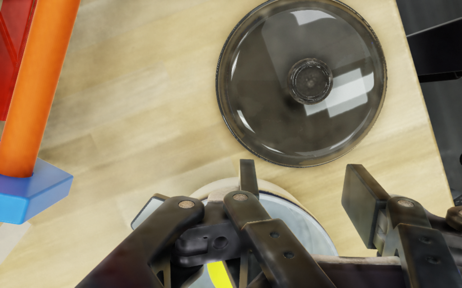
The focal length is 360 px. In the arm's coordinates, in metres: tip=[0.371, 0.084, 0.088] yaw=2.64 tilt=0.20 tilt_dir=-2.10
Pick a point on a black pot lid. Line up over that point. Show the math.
Black pot lid: at (311, 108)
Where the gripper would land: (275, 152)
Error right in the image ≈ 0.023 m
Error up in the image ≈ 0.032 m
Image right, in the arm's axes = (cos(yaw), sin(yaw)) = (cos(2.64), sin(2.64)) = (-0.877, 0.481)
Image up, in the arm's axes = (-sin(yaw), cos(yaw)) = (-0.481, -0.877)
Move = error right × image right + error up × image up = 0.023 × (-0.877, 0.481) + 0.032 × (-0.481, -0.877) = (-0.036, -0.017) m
Goal = tip + move = (0.371, 0.084) + (-0.036, -0.017) = (0.335, 0.067) m
Length of the move = √((-0.036)² + (-0.017)²) = 0.040 m
Lined up before moving (within 0.02 m)? 0.040 ≥ 0.02, so no
